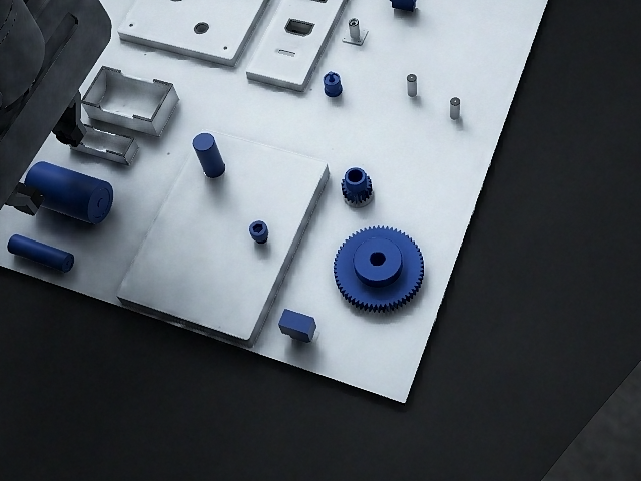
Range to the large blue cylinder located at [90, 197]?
63.7 cm
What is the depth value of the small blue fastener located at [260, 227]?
61.9 cm
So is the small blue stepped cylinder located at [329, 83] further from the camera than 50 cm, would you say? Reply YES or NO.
YES
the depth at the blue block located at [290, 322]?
58.0 cm
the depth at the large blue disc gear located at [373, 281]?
59.4 cm
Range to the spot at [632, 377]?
134.6 cm
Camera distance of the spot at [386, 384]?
58.0 cm
